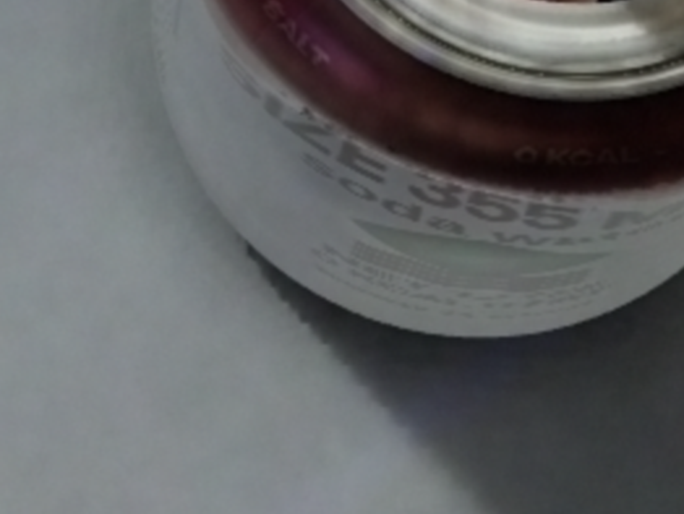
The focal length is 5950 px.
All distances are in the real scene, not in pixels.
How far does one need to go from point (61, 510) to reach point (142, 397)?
0.014 meters

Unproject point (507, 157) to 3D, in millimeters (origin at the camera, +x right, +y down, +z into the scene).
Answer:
(14, -8, 498)

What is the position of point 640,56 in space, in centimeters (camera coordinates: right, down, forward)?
(2.5, -1.7, 49.2)

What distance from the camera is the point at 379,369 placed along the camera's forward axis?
0.606m

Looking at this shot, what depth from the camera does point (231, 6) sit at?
50.2 centimetres

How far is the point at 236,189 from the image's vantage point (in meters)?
0.576

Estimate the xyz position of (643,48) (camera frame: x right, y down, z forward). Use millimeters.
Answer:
(25, -17, 492)

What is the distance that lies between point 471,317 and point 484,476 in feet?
0.094

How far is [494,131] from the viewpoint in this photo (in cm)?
49.5

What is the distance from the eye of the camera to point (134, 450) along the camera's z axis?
0.603 metres

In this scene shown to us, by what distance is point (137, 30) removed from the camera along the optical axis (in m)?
0.609

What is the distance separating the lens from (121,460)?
603mm

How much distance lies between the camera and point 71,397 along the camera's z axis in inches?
23.77

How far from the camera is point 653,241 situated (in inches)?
21.47
